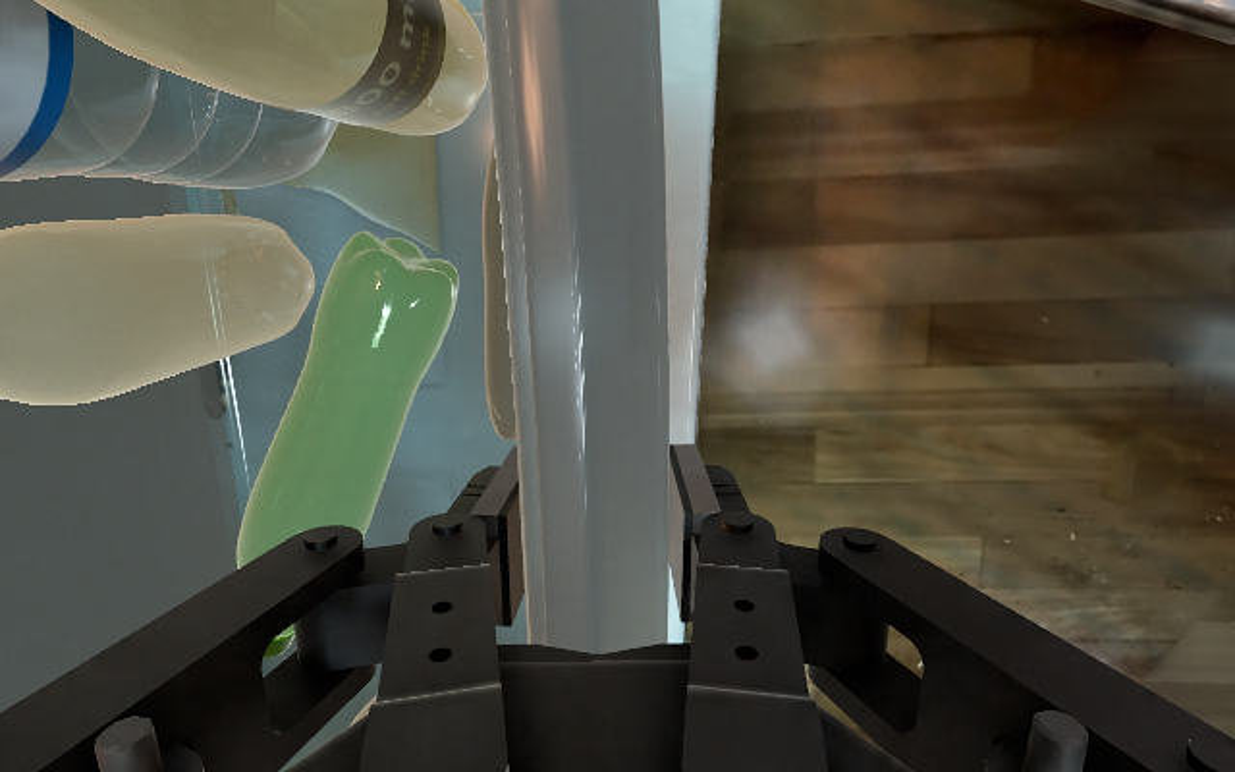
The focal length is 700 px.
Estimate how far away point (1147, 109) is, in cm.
39.6
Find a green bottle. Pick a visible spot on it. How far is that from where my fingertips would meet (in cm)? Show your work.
Where the fingertips would meet: pixel (602, 496), depth ≈ 15.3 cm
Green bottle: pixel (404, 303), depth ≈ 29.5 cm
Ahead = object depth - fingertip depth = 29.5 - 15.3 = 14.2 cm
Right of the fingertips ≈ -8.7 cm
Down from the fingertips ≈ -5.9 cm
Distance = √(ahead² + right² + down²) = √(14.2² + (-8.7)² + (-5.9)²) = 17.7 cm
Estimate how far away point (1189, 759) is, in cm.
6.7
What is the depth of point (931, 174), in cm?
41.5
